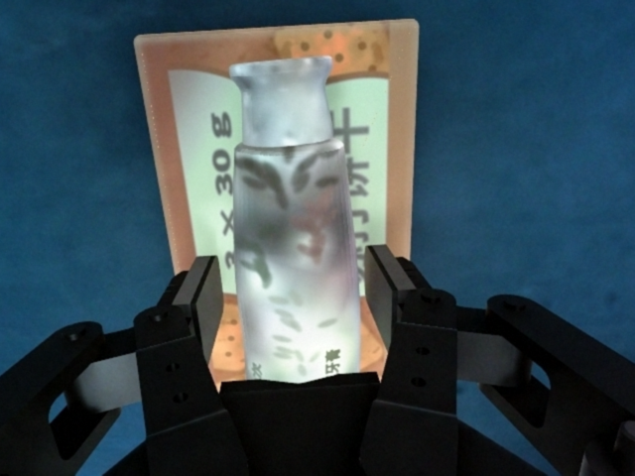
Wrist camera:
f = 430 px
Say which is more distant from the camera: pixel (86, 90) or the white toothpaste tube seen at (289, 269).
pixel (86, 90)
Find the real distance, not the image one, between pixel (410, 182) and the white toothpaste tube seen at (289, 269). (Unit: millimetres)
54 mm
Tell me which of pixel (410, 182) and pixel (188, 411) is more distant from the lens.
pixel (410, 182)
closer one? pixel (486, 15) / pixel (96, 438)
pixel (96, 438)
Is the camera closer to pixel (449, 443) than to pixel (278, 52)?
yes
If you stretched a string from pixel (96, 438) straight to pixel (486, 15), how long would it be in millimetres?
193 mm
